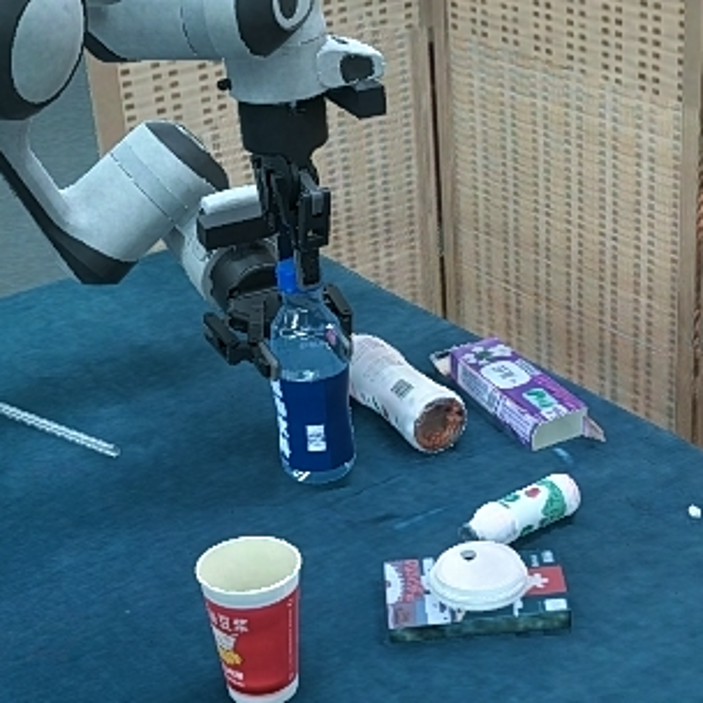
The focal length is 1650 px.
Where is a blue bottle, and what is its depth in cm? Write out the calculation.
Location: (313, 382)
Edge pixels: (303, 293), (318, 482)
Span in the image = sqrt((318 - 303)^2 + (482 - 293)^2) = 190 px
True span ≈ 18.3 cm
Distance from the camera = focal length * true span / span in the image = 1650 * 18.3 / 190 = 158.9 cm
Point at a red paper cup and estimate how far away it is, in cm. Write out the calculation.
Location: (260, 648)
Edge pixels: (211, 622), (298, 622)
Span in the image = 298 - 211 = 87 px
True span ≈ 6.5 cm
Distance from the camera = focal length * true span / span in the image = 1650 * 6.5 / 87 = 123.3 cm
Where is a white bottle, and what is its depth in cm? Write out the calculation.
Location: (375, 371)
Edge pixels: (382, 415), (416, 370)
Span in the image = sqrt((416 - 382)^2 + (415 - 370)^2) = 56 px
True span ≈ 5.6 cm
Distance from the camera = focal length * true span / span in the image = 1650 * 5.6 / 56 = 165.0 cm
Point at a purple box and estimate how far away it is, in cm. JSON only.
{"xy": [521, 389], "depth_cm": 163.5}
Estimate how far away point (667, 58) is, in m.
1.92
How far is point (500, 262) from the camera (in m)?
2.32
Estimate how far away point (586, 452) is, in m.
1.58
